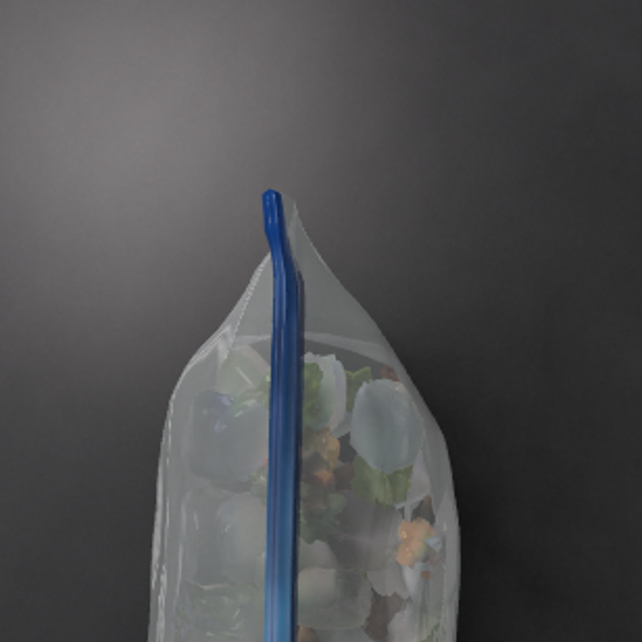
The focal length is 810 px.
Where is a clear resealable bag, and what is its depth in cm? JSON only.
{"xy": [319, 634], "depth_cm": 14.2}
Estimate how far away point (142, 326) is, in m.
0.274
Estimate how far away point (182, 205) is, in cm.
27.7
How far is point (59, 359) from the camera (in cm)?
27.4
